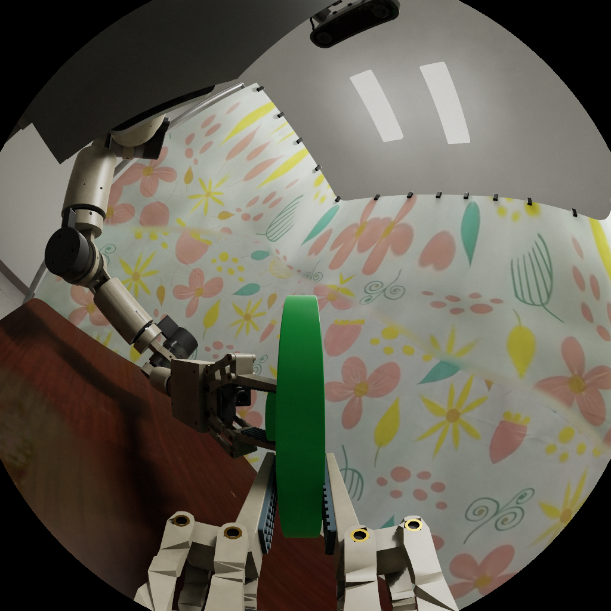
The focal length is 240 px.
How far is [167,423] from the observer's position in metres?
0.401

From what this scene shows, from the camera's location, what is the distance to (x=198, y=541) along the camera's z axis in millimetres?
42

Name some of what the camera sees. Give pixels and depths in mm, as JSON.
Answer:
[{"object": "green round plate", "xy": [300, 398], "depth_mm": 98}]

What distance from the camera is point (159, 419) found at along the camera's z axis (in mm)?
389

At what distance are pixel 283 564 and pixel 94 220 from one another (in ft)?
2.007

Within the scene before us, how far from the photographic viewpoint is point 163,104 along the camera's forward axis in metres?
0.191

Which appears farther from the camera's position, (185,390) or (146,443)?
(146,443)

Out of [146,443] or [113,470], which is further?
[146,443]

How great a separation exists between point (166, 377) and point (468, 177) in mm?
1976

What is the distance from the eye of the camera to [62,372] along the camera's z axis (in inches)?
9.45

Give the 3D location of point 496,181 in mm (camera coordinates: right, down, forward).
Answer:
(1342, -873, 1100)

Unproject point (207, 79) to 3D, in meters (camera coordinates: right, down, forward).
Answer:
(-0.122, -0.284, 0.179)

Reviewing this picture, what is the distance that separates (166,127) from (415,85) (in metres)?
1.512

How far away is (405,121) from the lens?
117.9 centimetres

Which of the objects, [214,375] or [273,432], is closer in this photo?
[273,432]

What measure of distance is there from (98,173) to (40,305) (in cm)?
35.0

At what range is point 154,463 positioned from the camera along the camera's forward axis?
0.254 m

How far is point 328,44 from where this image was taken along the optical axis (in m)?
0.207
